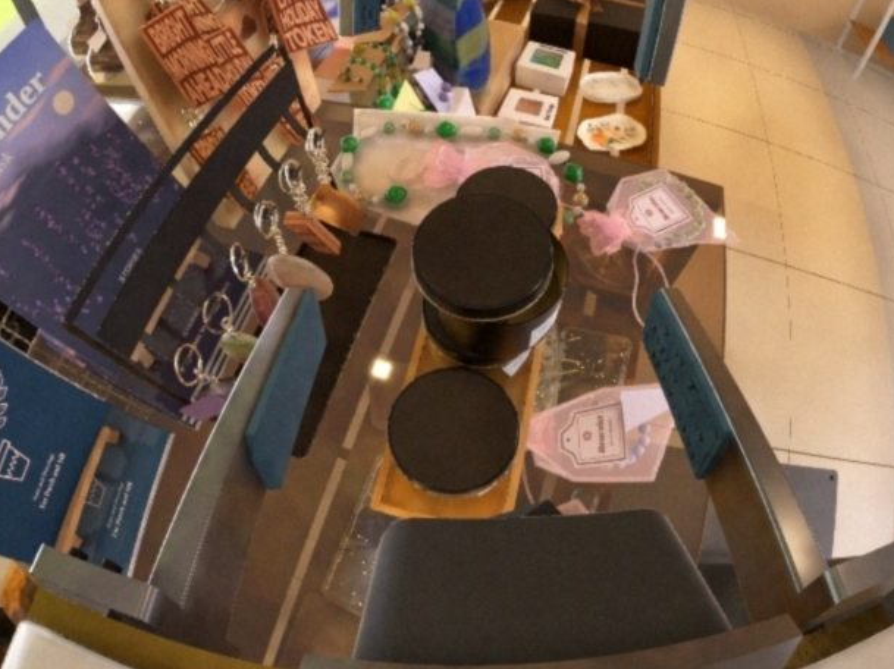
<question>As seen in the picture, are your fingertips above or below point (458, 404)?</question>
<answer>Above</answer>
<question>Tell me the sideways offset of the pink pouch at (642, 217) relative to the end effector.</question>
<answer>Right: 6 inches</answer>
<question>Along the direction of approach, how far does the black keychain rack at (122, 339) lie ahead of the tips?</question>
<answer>Approx. 1 inch</answer>
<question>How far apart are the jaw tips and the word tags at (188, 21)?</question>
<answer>Approx. 10 inches</answer>
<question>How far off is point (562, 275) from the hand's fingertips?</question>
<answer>Approx. 4 inches</answer>
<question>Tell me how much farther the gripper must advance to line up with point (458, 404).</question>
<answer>Approx. 2 inches</answer>
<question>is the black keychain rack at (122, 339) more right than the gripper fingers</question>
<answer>No</answer>
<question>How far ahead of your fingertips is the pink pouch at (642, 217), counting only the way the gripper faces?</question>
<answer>Approx. 9 inches</answer>
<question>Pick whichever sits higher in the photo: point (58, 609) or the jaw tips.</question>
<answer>The jaw tips</answer>
